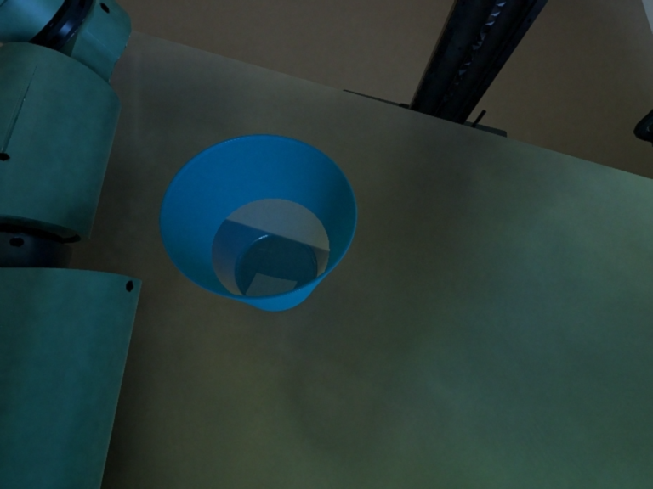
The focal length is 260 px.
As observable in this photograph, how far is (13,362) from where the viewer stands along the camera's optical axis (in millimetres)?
86

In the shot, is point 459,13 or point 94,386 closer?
point 94,386

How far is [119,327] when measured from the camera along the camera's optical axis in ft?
0.36

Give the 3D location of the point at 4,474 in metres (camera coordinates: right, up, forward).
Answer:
(-0.097, -0.069, 0.079)

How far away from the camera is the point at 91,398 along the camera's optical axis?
9.7cm

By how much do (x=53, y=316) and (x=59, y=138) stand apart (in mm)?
79

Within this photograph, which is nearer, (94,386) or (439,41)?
(94,386)

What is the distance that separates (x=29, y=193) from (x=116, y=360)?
76 millimetres

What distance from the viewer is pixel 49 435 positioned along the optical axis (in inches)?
3.38

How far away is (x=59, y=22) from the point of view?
0.13 m

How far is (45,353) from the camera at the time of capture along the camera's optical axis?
0.291 ft

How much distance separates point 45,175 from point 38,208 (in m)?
0.01

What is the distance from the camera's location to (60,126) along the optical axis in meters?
0.12

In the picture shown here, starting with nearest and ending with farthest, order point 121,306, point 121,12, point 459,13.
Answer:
point 121,306 → point 121,12 → point 459,13

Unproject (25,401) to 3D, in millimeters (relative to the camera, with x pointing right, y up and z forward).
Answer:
(-97, -51, 84)

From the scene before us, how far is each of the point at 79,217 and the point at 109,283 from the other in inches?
1.65

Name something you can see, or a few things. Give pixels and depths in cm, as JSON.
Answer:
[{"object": "blue plastic cup", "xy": [252, 230], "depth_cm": 14.8}]

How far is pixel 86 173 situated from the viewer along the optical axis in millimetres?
125
